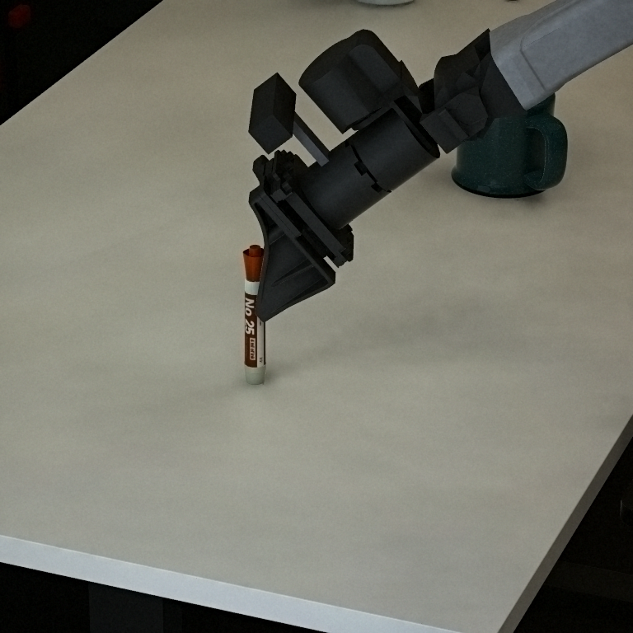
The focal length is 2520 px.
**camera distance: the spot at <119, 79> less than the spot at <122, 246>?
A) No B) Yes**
A

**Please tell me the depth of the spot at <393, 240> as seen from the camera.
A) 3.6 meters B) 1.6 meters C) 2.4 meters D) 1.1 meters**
C

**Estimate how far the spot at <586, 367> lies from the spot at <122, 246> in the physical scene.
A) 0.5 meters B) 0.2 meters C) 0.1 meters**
A

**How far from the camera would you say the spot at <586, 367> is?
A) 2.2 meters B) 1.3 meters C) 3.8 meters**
A

